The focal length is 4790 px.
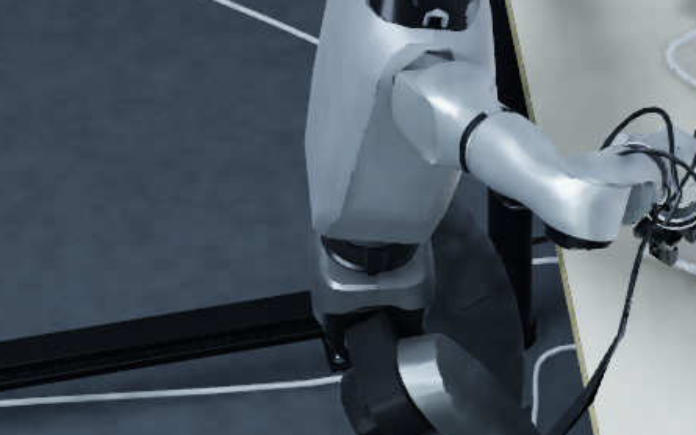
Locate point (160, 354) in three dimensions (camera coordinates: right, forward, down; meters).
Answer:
(-0.207, 5.287, 0.151)

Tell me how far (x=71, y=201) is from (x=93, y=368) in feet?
1.244

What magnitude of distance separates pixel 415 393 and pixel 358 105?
348mm

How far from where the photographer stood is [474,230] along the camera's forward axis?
4694 millimetres

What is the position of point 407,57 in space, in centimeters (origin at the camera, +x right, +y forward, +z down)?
(5.2, 420.6, -14.1)

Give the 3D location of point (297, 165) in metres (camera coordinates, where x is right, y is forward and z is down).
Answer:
(-0.059, 5.632, -0.062)

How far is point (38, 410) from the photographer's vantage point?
17.624 feet

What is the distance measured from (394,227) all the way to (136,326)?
934 mm

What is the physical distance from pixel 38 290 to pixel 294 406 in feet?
1.142

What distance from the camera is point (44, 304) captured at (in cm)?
548.5

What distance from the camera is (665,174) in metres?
4.136

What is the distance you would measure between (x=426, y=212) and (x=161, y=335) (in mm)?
963

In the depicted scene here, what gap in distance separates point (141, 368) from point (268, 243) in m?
0.238

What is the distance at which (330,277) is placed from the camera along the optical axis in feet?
14.722

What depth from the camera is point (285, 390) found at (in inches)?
211.98

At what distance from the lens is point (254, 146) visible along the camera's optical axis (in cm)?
565.6

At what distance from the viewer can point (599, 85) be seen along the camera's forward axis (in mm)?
4601

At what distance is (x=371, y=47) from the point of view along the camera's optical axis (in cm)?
421.3
